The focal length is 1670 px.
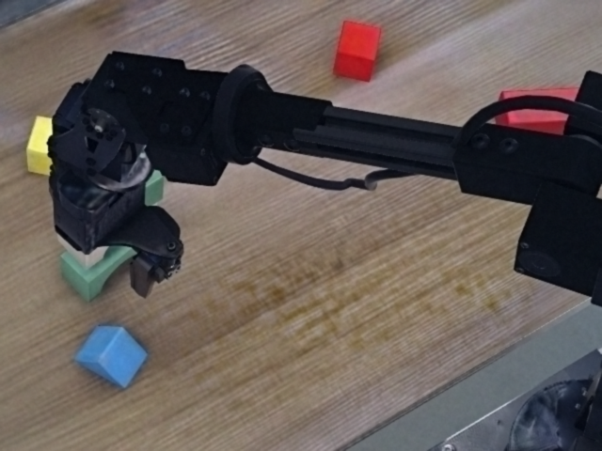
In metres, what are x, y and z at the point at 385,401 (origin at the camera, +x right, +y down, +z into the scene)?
(0.057, 0.119, 1.125)

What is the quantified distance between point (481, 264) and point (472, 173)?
1.345 ft

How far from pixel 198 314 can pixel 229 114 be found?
0.34 meters

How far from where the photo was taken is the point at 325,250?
1.18m

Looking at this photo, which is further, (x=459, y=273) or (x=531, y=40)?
(x=531, y=40)

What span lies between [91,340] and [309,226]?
178 millimetres

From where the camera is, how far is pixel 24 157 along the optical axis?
1.19 meters

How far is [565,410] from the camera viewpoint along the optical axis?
1.02 m

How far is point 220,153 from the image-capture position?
0.84 metres

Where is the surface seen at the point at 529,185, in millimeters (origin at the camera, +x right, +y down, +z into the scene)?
(105, -18, 769)

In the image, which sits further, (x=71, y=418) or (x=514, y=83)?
(x=514, y=83)

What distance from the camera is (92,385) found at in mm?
1110

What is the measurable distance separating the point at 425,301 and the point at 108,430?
0.784 ft

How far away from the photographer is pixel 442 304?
1.17 metres

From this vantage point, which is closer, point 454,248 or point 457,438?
point 457,438

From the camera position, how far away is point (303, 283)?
116.3 cm

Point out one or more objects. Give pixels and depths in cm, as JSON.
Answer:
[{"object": "blue block", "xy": [114, 348], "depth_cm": 110.4}, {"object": "green arch block", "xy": [111, 258], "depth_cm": 112.3}, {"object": "red cube", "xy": [360, 38], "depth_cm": 123.1}]

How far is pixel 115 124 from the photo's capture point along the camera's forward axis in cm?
86.7
